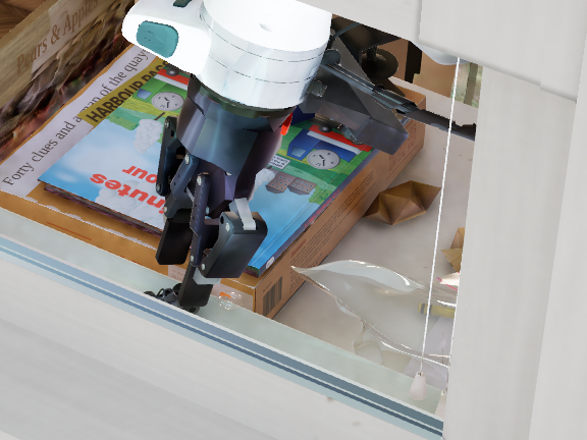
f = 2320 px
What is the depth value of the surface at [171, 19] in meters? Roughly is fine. approx. 1.5 meters
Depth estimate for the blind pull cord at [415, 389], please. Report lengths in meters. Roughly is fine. approx. 1.6 meters
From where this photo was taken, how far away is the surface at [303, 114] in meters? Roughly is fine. approx. 1.9 meters
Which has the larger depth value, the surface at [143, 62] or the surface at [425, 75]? the surface at [425, 75]
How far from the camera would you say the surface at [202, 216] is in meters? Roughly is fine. approx. 1.6 meters
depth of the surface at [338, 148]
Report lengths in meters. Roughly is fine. approx. 1.9 meters
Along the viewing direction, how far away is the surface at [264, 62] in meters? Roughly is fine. approx. 1.5 meters
